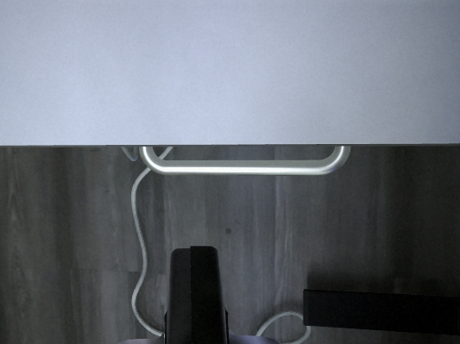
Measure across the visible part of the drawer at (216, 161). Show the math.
Physical size ≈ 10.3 cm
Opposite edges: (142, 161), (346, 161)
Size in pixels = 346 − 142 = 204 px
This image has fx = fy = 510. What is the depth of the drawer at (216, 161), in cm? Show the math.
Depth = focal length × physical size / size in pixels = 510 × 10.3 / 204 = 25.8 cm
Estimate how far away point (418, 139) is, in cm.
12.0
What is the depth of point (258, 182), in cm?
100.9
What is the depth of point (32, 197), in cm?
112.5
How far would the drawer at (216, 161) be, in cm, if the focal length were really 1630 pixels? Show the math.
Depth = focal length × physical size / size in pixels = 1630 × 10.3 / 204 = 82.3 cm
